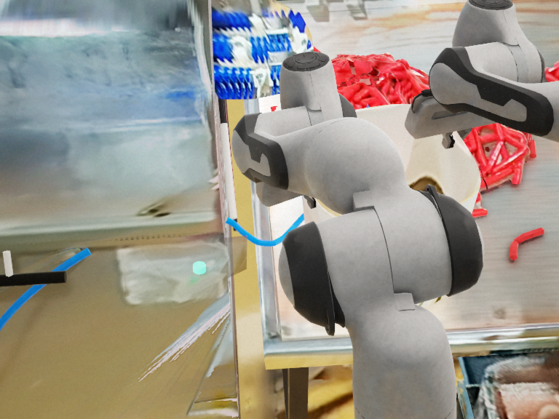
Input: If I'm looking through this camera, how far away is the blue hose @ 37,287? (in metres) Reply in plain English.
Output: Looks like 1.68 m.
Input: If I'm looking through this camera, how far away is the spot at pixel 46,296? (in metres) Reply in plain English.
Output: Looks like 1.77 m.
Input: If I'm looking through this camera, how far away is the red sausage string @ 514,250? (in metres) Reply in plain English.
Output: Looks like 1.82 m.
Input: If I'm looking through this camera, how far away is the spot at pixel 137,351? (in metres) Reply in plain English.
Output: Looks like 1.92 m.
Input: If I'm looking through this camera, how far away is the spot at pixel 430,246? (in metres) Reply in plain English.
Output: Looks like 0.95 m.
